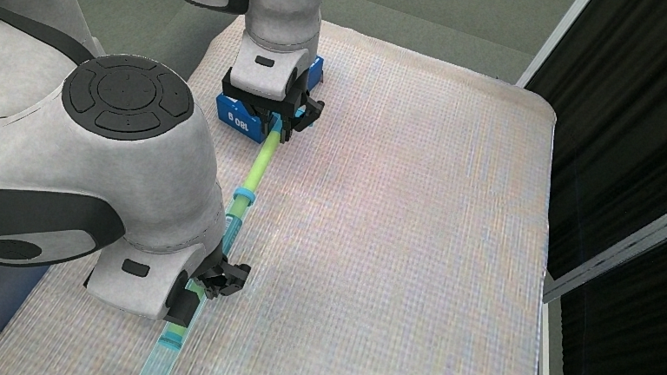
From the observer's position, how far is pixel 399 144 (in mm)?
849

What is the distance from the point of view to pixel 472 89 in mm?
955

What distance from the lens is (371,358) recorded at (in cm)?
63.7

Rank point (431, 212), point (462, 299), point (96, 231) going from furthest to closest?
point (431, 212), point (462, 299), point (96, 231)

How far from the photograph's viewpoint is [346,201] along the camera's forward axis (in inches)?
30.19

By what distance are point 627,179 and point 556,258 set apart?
0.37 metres

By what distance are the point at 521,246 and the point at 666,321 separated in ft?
1.46

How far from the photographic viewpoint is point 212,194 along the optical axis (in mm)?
353

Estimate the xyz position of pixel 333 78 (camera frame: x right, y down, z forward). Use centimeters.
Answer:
(0.1, -22.4, 91.7)

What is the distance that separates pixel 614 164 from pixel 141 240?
1.12 meters

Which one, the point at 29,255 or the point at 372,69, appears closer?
the point at 29,255

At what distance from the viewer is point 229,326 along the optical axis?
2.076ft

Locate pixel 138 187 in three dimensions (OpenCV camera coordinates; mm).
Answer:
(-121, 0, 277)

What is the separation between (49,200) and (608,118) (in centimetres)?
117.9

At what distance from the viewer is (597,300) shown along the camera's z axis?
1.18 m

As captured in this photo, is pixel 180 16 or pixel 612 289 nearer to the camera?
pixel 612 289

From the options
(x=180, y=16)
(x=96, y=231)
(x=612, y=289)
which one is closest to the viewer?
(x=96, y=231)

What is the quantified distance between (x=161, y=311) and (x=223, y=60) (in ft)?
2.17

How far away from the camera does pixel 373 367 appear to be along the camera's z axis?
63.0 centimetres

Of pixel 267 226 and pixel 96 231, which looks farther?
pixel 267 226

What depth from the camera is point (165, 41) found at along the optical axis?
6.205ft

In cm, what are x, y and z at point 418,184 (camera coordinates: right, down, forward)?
(15.3, -0.5, 80.6)

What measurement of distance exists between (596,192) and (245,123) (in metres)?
0.93
